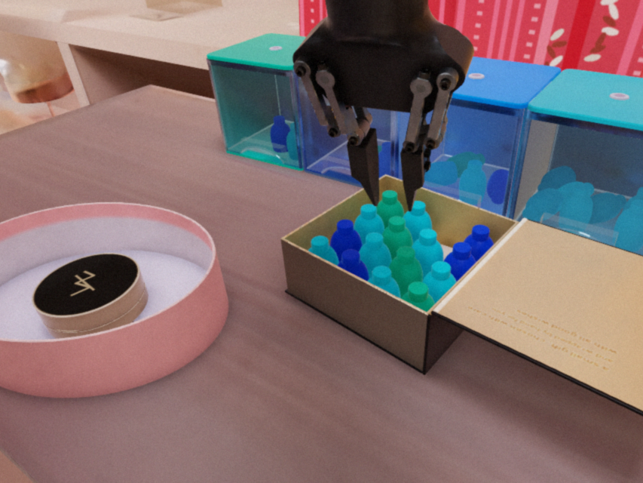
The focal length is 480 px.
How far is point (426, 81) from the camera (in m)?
0.24
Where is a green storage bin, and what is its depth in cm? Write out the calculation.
Position in the image: (264, 111)
Endpoints: (254, 159), (256, 36)
Size in the image = √((256 − 254)² + (159 − 36)²) = 123 px
Physical size ≈ 14.9 cm
Depth = focal length × physical size / size in the image = 480 × 14.9 / 123 = 58.1 cm
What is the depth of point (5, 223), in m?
0.39
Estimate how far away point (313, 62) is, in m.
0.26
